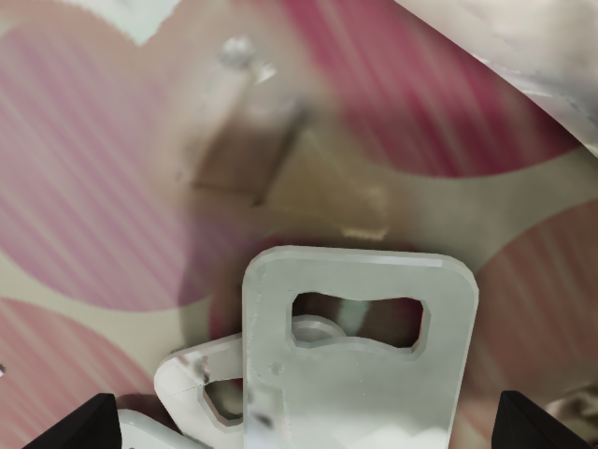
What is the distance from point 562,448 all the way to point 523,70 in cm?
5.8

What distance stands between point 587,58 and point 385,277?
53 mm

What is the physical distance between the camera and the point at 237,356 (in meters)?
0.14

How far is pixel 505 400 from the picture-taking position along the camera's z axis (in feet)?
0.35

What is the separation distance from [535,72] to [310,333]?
0.07 meters

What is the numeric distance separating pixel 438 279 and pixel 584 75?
0.05 metres

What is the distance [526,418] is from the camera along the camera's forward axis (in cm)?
9.6

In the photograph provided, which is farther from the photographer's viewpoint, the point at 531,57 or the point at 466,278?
the point at 466,278

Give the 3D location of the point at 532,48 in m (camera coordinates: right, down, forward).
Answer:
(0.036, -0.027, 0.090)

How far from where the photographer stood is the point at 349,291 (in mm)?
121

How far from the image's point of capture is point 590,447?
0.282ft

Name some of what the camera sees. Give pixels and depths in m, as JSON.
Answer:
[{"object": "blank bottle opener", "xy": [303, 384], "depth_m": 0.133}]

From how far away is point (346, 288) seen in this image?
0.396ft

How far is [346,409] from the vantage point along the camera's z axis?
136 millimetres

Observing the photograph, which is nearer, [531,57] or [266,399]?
[531,57]

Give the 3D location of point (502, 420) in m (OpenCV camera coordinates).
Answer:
(0.037, 0.036, 0.108)

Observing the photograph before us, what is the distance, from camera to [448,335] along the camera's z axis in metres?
0.12
